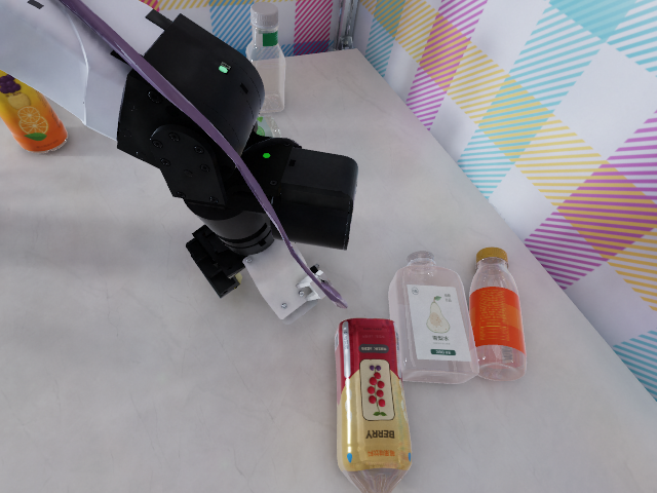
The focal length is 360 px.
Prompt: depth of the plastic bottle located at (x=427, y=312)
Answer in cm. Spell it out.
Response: Forty centimetres

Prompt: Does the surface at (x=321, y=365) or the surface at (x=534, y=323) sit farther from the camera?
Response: The surface at (x=534, y=323)

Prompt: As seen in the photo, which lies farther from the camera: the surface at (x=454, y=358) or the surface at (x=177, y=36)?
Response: The surface at (x=454, y=358)

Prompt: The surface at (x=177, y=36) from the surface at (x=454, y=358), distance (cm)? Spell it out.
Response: Thirty-six centimetres

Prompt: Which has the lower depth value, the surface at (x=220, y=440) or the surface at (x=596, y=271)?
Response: The surface at (x=220, y=440)

